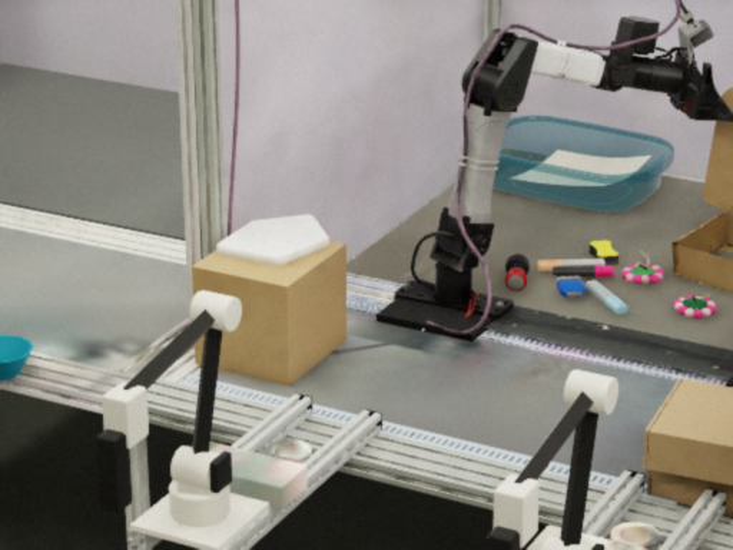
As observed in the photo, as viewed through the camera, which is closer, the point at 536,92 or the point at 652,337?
the point at 652,337

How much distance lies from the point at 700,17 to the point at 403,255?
775 millimetres

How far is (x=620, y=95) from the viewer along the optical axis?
437.4cm

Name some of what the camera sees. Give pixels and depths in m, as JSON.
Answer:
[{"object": "pink flower ornament", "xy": [633, 271], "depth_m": 3.870}, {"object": "teal plastic basin", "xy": [524, 171], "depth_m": 4.203}, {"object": "white slab", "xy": [302, 232], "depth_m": 3.598}]

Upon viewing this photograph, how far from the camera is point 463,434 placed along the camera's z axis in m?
3.35

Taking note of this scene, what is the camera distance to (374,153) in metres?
4.11

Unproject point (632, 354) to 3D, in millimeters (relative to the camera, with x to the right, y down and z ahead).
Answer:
(430, 129, 3586)

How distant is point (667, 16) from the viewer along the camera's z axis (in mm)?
4266

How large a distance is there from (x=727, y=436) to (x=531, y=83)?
4.998 feet

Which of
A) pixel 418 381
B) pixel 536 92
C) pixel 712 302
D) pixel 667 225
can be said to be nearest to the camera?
pixel 418 381

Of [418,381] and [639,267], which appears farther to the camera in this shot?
[639,267]

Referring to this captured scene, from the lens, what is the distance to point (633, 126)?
4386 mm

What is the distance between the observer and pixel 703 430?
3.09 m

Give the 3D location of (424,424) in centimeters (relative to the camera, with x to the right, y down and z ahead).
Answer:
(8.9, 22.9, 338.2)

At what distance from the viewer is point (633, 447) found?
3.31 m

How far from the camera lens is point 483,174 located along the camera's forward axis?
3.70 m

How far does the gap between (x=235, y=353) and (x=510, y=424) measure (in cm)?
46.6

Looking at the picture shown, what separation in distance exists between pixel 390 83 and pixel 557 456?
106.1cm
